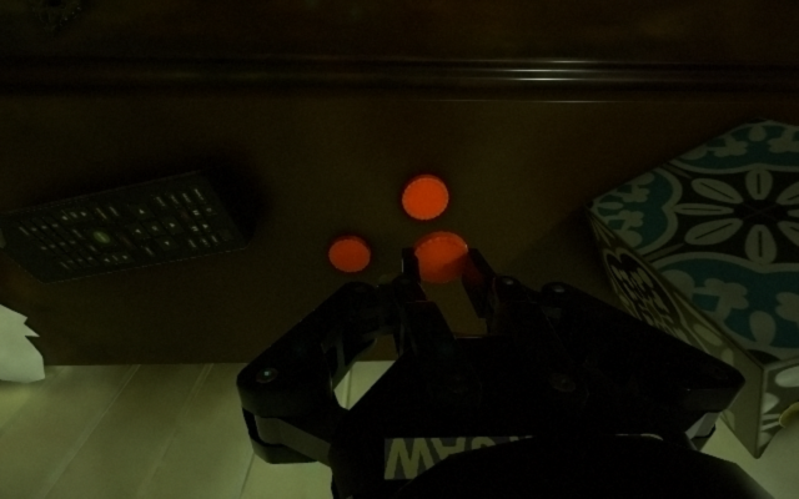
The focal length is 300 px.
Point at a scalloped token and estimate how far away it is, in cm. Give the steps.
Position in the image: (435, 193)
Endpoints: (401, 197), (448, 197)
Size in pixels = 448 - 401 = 47 px
Physical size ≈ 3.2 cm
Depth = focal length · physical size / size in pixels = 300 · 3.2 / 47 = 20.4 cm
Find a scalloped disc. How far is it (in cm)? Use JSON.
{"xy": [438, 253], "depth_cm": 16.1}
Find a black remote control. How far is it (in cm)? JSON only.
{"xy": [46, 251], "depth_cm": 19.8}
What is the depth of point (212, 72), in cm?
16.7
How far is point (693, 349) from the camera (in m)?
0.09
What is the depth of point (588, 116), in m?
0.18
